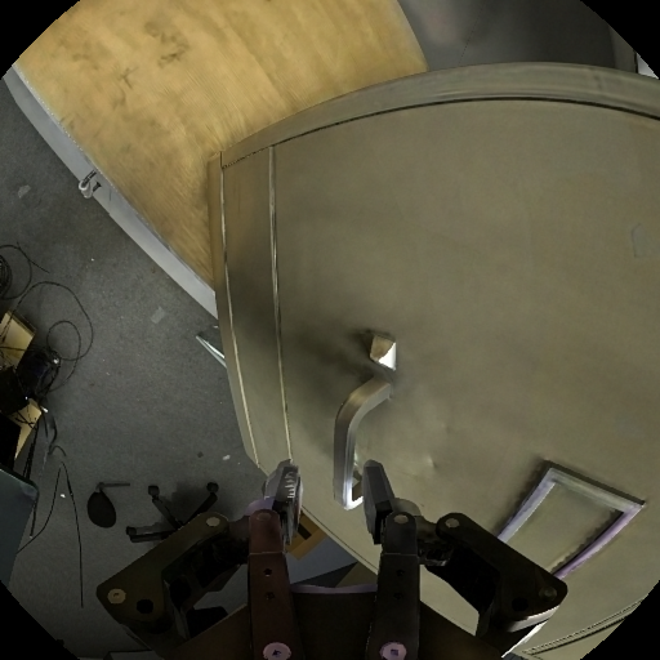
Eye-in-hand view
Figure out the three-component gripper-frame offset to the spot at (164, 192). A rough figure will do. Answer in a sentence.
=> Expressed in the hand's own frame, the displacement to the spot at (164, 192) is 0.16 m left, 0.20 m up and 0.09 m forward.
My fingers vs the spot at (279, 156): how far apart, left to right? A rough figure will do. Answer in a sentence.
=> The left/right gap between the gripper fingers and the spot at (279, 156) measures 0.03 m left.
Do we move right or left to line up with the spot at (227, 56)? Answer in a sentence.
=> To line up with the spot at (227, 56), the gripper must shift left.
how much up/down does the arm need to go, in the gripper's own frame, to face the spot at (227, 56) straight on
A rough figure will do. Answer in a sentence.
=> The gripper's vertical error to the spot at (227, 56), expressed in its own frame, is 0.37 m up.
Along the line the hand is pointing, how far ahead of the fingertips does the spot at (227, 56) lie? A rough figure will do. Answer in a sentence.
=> To be level with the spot at (227, 56), the gripper must still advance 0.08 m.
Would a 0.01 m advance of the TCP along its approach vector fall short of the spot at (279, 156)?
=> Yes.
